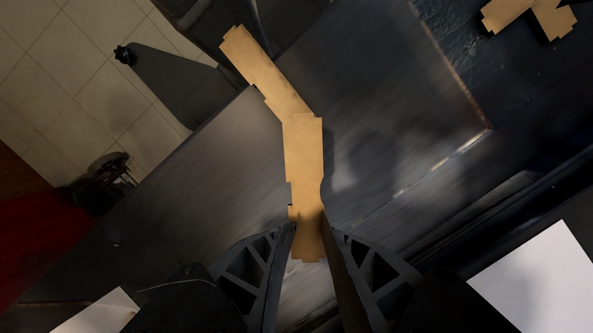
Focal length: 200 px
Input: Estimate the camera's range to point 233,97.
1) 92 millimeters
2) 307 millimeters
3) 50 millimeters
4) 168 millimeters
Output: 4
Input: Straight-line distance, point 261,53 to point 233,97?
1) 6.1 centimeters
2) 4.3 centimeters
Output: 2
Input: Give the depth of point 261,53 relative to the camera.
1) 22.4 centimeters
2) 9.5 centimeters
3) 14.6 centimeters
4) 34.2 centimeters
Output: 3
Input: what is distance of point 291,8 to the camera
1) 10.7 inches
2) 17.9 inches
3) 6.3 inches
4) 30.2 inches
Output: 4
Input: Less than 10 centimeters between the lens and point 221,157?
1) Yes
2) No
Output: 2
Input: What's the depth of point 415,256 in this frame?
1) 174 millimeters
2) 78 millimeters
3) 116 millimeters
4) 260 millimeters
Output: 1
